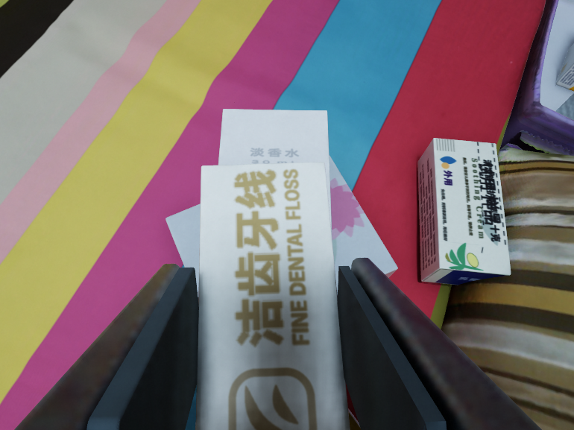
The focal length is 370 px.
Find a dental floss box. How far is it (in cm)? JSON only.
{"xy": [262, 390], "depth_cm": 7.2}
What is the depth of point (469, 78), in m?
0.232
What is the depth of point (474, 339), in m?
0.165
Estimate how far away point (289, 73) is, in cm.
23.6
